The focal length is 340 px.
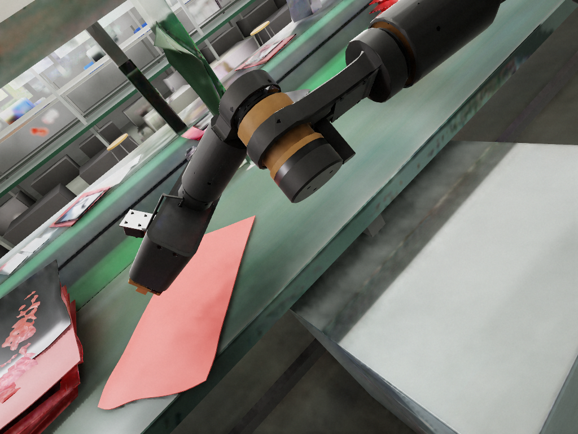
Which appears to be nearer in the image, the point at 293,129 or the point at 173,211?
the point at 293,129

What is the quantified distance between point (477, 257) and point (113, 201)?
109.2 centimetres

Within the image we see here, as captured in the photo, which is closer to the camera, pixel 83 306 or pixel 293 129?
pixel 293 129

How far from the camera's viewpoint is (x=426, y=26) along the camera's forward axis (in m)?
0.248

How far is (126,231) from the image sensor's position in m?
0.397

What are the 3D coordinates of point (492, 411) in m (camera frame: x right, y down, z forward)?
(0.203, 0.193, 0.336)

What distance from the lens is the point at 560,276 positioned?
38.9 centimetres

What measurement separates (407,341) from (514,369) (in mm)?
115

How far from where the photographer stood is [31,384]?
0.465 m

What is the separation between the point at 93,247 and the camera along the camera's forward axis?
89.6 centimetres

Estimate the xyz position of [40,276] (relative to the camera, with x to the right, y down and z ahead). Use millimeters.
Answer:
(-508, 122, 690)

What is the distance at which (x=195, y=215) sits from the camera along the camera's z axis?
345 millimetres

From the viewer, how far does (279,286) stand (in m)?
0.427

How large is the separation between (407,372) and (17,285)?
116.9 cm

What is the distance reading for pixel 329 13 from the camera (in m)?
1.441

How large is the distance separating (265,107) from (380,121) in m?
0.388

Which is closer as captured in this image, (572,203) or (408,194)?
(572,203)

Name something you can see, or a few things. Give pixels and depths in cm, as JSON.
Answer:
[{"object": "pinkish-red padded pouch", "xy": [15, 374], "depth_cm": 48.6}, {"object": "dark grey pouch", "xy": [48, 286], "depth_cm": 64.2}, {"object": "flat coral-red sheet", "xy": [192, 303], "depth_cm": 48.8}]
